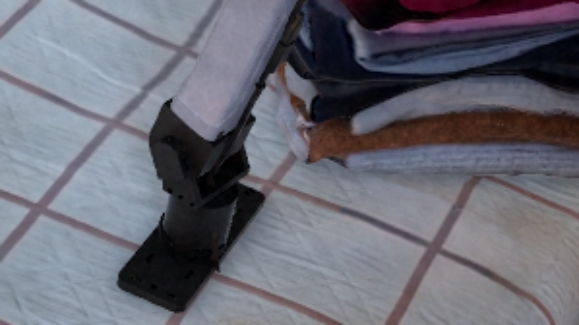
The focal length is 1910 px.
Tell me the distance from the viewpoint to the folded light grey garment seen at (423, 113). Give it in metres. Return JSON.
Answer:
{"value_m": 1.91}
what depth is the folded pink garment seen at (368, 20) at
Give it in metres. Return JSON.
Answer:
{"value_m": 1.78}
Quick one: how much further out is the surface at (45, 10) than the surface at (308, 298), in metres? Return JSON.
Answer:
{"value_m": 0.29}
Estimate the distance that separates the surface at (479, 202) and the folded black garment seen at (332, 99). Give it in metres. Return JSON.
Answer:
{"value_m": 0.19}
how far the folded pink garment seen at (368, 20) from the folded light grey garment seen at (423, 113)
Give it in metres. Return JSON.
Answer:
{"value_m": 0.16}
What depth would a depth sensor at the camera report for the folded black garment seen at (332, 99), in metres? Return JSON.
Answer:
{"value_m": 1.88}
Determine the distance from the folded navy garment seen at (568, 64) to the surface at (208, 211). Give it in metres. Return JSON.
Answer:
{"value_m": 0.40}
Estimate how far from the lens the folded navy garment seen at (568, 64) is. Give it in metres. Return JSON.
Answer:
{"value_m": 1.89}
